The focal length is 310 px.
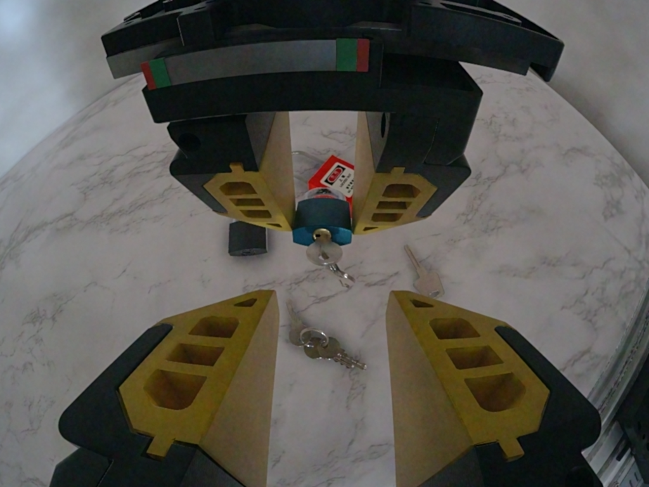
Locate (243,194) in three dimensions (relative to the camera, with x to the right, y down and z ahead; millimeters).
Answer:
(-25, -15, 91)

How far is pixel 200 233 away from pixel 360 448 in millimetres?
220

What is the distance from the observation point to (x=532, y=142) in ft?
1.015

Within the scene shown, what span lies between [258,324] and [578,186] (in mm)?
401

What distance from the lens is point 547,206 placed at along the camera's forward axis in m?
0.268

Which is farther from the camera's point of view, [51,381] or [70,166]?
[70,166]

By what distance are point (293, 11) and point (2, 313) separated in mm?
450

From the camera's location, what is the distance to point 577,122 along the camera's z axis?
0.336 meters

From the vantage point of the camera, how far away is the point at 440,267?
0.796 feet

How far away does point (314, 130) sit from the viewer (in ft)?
1.025

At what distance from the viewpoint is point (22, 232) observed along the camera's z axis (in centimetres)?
27.0

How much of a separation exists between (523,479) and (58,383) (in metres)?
0.345

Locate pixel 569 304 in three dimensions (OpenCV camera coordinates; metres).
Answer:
(0.232, 0.057, 0.222)

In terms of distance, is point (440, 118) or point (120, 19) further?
point (120, 19)

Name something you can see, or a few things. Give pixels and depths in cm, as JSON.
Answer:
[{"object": "keys", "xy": [332, 256], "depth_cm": 11.5}, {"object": "small blue padlock", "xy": [314, 210], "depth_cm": 13.2}, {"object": "key", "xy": [424, 285], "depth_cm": 23.4}]

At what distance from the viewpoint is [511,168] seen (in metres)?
0.289

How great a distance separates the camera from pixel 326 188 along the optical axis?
15.7 centimetres

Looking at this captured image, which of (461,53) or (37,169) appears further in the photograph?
(37,169)
